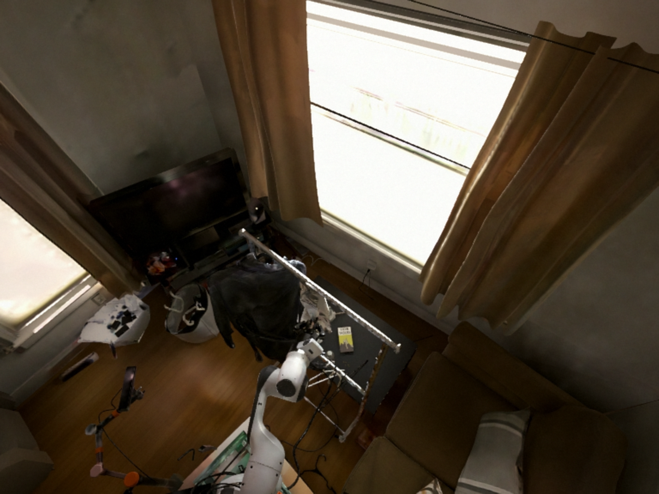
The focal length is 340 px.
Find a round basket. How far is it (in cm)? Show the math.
Position in the image: (196, 331)
Edges: (181, 287), (195, 342)
Apparent size = √((195 - 181)² + (342 - 287)²) = 57 px
Physical size ≈ 47.8 cm
Depth = focal length × physical size / apparent size = 340 × 47.8 / 57 = 285.1 cm
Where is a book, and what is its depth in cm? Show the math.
Position in the image: (347, 339)
Edges: (344, 327), (347, 352)
Apparent size = √((347 - 344)² + (352 - 327)²) = 25 px
Physical size ≈ 17.3 cm
Depth = focal length × physical size / apparent size = 340 × 17.3 / 25 = 235.3 cm
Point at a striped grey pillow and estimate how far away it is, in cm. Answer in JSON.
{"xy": [495, 445], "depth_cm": 188.9}
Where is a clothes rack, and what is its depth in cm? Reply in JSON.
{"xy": [383, 351], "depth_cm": 121.7}
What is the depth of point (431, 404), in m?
2.15
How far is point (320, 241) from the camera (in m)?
3.14
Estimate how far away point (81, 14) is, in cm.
177.7
